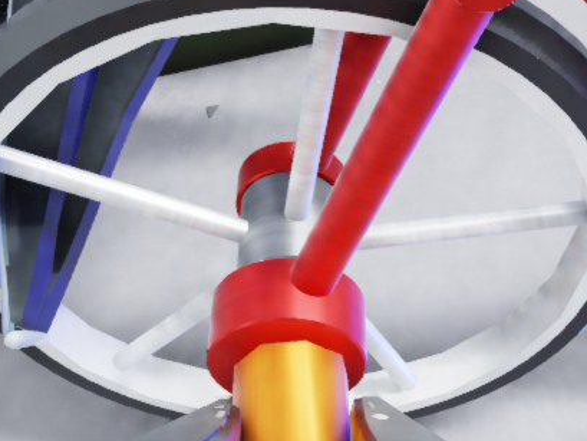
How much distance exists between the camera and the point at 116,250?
0.213 metres

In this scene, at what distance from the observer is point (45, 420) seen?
7.31 inches

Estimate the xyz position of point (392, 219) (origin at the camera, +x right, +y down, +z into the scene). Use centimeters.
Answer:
(2.2, 0.0, 20.9)

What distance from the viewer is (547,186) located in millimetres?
210

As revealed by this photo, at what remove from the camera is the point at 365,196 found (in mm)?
105

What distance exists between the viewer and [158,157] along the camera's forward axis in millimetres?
233

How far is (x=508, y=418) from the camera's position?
0.566ft

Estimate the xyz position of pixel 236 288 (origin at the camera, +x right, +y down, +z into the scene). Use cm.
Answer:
(-0.7, 0.9, 12.2)

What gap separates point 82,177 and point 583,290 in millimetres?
73

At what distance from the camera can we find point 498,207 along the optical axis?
0.681 feet

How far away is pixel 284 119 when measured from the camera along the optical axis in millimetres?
236

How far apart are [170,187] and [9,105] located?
0.374ft

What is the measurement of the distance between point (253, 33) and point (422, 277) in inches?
3.49

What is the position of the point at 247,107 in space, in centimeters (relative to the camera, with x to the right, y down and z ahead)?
(-1.2, -2.9, 24.1)

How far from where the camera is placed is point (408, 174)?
0.715ft
